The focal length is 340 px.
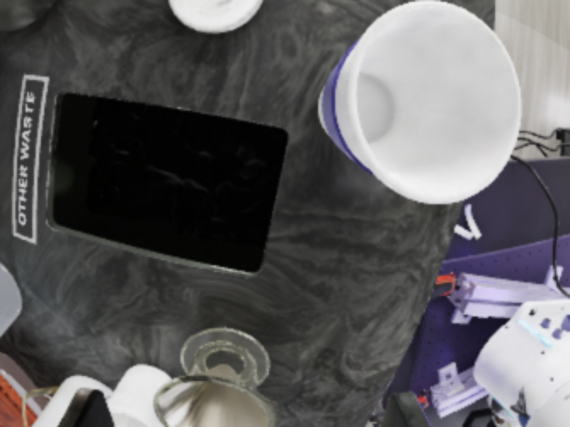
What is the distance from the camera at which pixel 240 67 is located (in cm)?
26.7

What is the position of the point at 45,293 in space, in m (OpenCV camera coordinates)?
(-0.273, 0.100, 0.321)

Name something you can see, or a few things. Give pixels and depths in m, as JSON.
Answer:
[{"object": "white cup", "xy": [399, 108], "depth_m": 0.260}, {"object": "funnel", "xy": [227, 407], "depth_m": 0.311}, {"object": "white round lid", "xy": [203, 2], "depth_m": 0.239}]

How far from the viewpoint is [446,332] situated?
49.1cm

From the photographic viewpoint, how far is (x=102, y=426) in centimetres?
8.0

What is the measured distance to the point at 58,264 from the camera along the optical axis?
311 mm

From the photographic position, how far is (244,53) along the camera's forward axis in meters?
0.26

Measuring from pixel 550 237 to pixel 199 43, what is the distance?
1.978 ft

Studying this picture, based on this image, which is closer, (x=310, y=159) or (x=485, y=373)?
(x=310, y=159)

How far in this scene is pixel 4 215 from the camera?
294 millimetres

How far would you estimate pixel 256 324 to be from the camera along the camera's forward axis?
33.5 centimetres

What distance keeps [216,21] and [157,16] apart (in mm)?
62

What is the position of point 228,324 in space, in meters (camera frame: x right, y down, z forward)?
(-0.055, 0.113, 0.334)

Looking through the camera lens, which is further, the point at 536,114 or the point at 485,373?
the point at 536,114

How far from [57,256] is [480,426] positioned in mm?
793

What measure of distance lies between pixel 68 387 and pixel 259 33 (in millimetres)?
449

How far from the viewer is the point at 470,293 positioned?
0.43 metres

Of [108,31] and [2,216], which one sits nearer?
[108,31]
